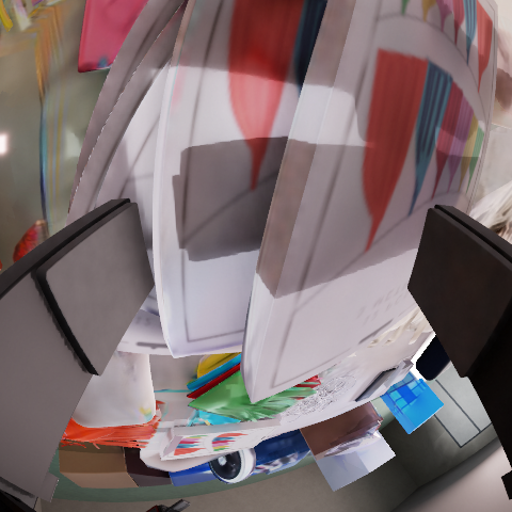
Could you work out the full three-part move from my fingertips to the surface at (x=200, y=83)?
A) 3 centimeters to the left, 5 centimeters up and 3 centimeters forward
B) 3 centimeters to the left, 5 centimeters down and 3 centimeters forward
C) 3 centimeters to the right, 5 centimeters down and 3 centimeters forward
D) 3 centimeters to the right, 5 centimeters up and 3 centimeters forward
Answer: A
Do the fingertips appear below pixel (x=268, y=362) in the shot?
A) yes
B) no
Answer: B
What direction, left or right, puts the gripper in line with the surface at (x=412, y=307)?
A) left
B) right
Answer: B
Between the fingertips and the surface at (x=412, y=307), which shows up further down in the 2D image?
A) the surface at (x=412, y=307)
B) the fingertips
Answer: A
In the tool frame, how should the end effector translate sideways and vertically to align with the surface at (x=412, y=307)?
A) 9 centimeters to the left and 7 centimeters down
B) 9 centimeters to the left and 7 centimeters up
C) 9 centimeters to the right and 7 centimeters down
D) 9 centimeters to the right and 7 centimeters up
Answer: C
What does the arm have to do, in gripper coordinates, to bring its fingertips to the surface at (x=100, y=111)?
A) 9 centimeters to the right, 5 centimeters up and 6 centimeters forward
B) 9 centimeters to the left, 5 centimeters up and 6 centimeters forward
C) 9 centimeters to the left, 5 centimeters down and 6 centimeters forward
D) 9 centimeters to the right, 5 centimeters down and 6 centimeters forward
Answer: B
